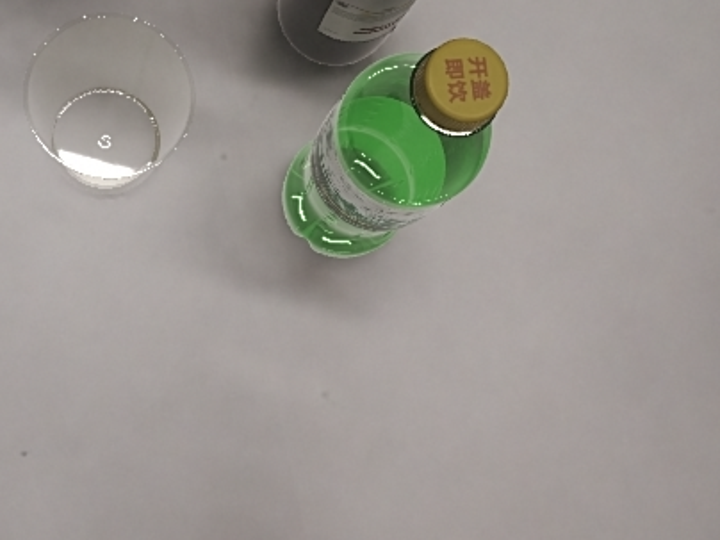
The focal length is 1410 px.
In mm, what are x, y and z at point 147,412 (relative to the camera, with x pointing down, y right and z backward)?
(70, -104, -689)

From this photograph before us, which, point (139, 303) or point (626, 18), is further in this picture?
point (626, 18)

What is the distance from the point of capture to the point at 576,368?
73.5 centimetres

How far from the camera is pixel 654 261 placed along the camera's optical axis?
0.751 m

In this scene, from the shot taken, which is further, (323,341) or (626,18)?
(626,18)

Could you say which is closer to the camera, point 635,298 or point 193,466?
point 193,466

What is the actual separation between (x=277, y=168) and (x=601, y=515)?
242 millimetres

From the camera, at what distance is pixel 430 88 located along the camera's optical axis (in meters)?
0.481

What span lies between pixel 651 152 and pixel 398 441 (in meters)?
0.207

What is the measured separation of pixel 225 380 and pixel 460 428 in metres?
0.122

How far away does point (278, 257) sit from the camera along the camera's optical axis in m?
0.712

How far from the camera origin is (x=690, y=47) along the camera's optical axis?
30.36 inches

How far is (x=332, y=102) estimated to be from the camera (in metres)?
0.727

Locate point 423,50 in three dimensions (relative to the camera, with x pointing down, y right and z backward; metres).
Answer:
(-0.115, 0.033, -0.741)

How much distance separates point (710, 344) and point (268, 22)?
0.940 feet

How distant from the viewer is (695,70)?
0.770 m

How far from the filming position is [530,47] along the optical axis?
75.3cm
